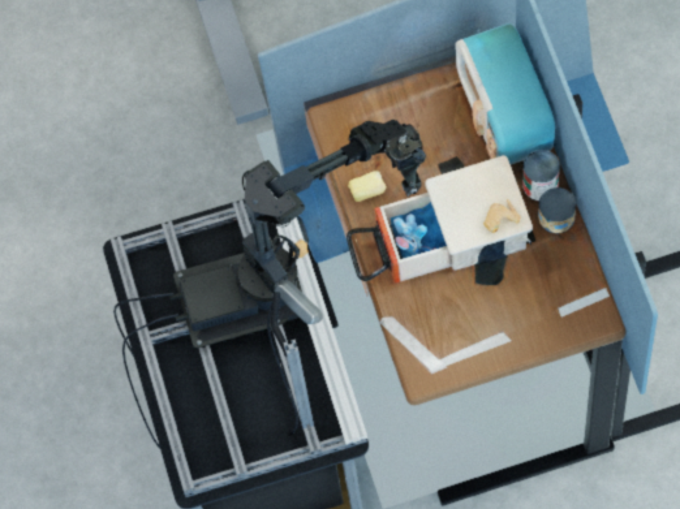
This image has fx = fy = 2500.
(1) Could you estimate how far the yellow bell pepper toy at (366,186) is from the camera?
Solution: ~4.4 meters
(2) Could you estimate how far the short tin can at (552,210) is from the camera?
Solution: ~4.3 meters
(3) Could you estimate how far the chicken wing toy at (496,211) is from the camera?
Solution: ~4.3 meters
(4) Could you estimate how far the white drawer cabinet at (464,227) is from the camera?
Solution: ~4.3 meters
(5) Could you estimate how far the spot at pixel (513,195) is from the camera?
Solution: ~4.3 meters
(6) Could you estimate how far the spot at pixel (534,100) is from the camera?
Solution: ~4.3 meters
